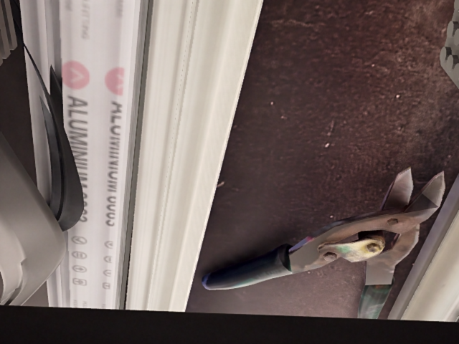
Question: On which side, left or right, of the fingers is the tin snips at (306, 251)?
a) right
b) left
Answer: a

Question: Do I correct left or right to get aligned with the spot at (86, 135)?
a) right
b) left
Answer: b

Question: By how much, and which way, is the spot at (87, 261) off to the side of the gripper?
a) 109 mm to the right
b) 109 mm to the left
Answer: b

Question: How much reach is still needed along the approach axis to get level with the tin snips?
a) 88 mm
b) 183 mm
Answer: b

